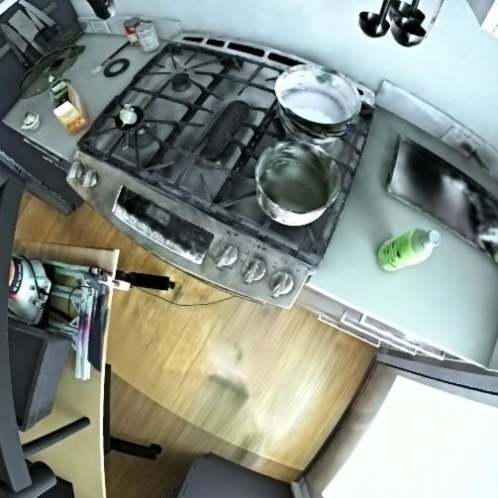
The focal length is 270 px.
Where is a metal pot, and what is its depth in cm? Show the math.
Position in the image: (298, 171)
Opposite edges: (264, 211), (314, 144)
Apparent size = √((314 − 264)² + (211 − 144)²) = 84 px
True size ≈ 18.4 cm
Distance from the camera = focal length × true size ÷ apparent size = 270 × 18.4 ÷ 84 = 59.1 cm
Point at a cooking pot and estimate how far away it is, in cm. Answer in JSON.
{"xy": [321, 96], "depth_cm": 70.1}
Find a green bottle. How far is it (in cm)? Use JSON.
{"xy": [398, 249], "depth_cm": 48.9}
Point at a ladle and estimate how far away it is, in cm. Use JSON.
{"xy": [372, 24], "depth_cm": 32.8}
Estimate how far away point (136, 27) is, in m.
0.821
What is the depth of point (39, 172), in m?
1.269
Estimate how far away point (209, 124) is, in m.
0.789
